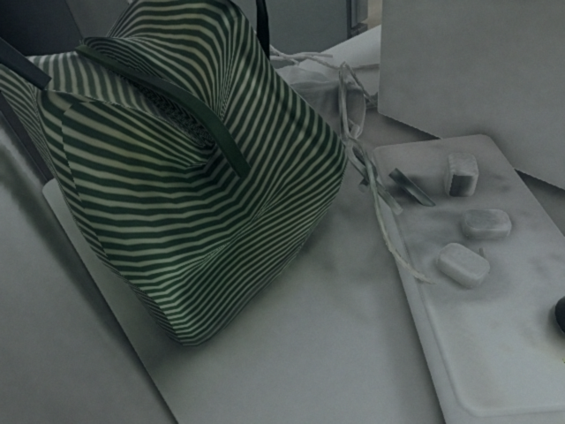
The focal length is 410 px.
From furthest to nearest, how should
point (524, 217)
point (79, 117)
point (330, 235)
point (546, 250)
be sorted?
point (330, 235) > point (524, 217) > point (546, 250) > point (79, 117)

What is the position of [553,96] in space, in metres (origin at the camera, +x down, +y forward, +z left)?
(-0.088, 0.314, -0.208)

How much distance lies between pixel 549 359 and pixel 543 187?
7.86 inches

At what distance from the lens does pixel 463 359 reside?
22.5 cm

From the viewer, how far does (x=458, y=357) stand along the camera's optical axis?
22.6 centimetres

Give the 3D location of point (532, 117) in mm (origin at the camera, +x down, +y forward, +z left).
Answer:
(-78, 335, -205)

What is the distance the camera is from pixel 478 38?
13.22 inches

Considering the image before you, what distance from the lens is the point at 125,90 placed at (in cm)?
26.3

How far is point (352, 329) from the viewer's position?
0.287m

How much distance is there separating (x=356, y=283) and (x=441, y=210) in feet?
0.277

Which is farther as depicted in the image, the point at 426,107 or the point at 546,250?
the point at 426,107

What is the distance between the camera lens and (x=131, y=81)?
0.283 m

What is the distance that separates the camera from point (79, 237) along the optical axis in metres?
0.391

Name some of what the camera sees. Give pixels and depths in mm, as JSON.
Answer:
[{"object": "green striped lunch bag", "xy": [206, 117], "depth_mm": 216}, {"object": "white power cord", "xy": [310, 56], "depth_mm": 556}]

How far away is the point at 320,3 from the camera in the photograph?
70.6cm

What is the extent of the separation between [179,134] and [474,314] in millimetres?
198

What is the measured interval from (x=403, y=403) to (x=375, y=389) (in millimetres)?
17

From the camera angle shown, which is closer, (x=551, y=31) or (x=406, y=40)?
(x=551, y=31)
